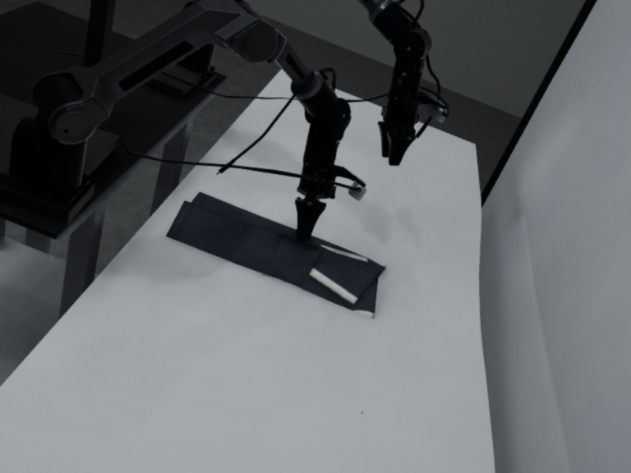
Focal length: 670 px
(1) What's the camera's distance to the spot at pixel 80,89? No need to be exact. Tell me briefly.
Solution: That's 1.0 metres.
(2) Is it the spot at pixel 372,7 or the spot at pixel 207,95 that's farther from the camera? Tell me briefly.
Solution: The spot at pixel 207,95 is more distant.
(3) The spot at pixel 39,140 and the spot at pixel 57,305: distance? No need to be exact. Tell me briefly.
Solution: It's about 0.8 metres.
